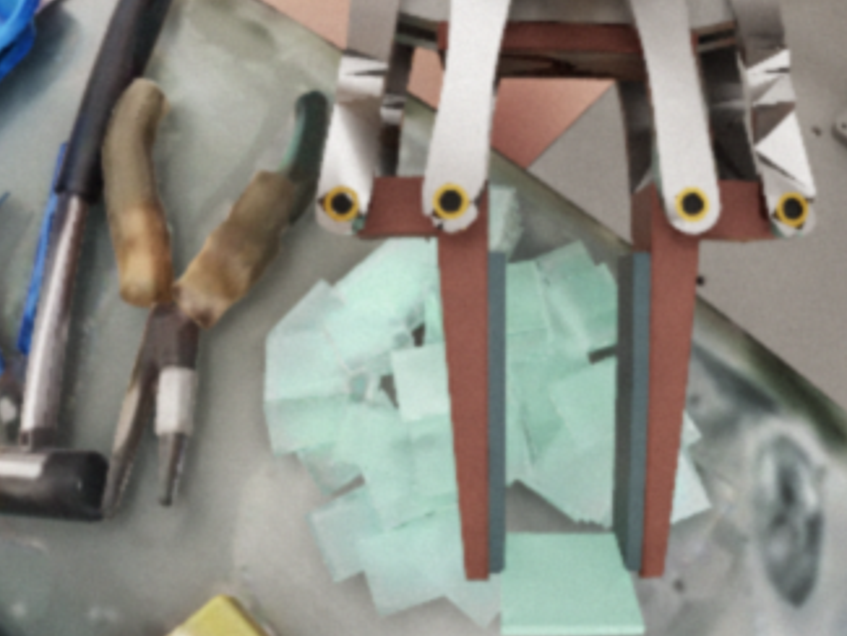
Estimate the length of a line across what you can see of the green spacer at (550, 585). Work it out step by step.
Physical size ≈ 2.4 cm
Edges: (500, 585), (633, 585)
Apparent size = 633 − 500 = 133 px
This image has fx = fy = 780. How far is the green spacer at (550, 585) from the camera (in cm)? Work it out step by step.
Distance from the camera = focal length × physical size ÷ apparent size = 780 × 2.4 ÷ 133 = 14.1 cm
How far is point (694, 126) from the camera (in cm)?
12.5
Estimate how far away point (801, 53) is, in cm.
73.4
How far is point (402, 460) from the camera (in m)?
0.24
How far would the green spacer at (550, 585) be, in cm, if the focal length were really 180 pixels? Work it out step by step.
Distance from the camera = focal length × physical size ÷ apparent size = 180 × 2.4 ÷ 133 = 3.2 cm
